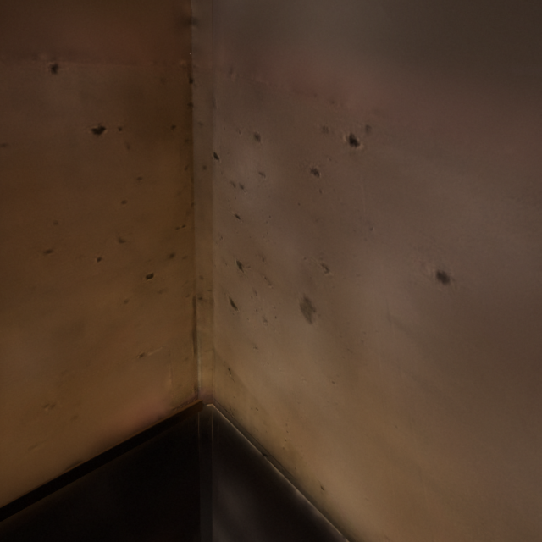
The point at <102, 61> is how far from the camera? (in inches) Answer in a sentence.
It's roughly 21.3 inches from the lens.
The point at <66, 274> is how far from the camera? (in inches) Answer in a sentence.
It's roughly 24.5 inches from the lens.
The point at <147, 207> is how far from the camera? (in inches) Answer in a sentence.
It's roughly 25.9 inches from the lens.
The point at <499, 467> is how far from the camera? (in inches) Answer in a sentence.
It's roughly 18.3 inches from the lens.
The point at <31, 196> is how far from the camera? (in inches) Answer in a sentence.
It's roughly 21.7 inches from the lens.
